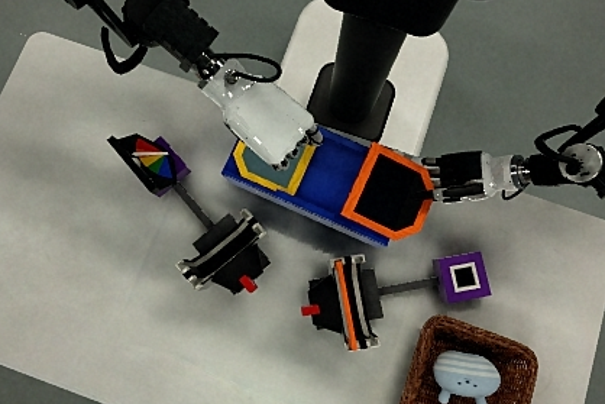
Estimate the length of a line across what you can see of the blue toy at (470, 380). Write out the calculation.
Real size ≈ 10.3 cm
Opposite edges: (434, 375), (499, 384)
Size in the image = sqrt((499 - 434)^2 + (384 - 375)^2) = 66 px
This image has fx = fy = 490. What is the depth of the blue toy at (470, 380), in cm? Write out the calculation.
Distance = focal length * real size / size in the image = 490 * 10.3 / 66 = 76.5 cm
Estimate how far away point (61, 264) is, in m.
0.893
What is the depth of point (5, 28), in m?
1.824
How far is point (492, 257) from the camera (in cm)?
90.3
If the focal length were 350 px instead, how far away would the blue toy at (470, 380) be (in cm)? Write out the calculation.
Distance = focal length * real size / size in the image = 350 * 10.3 / 66 = 54.6 cm
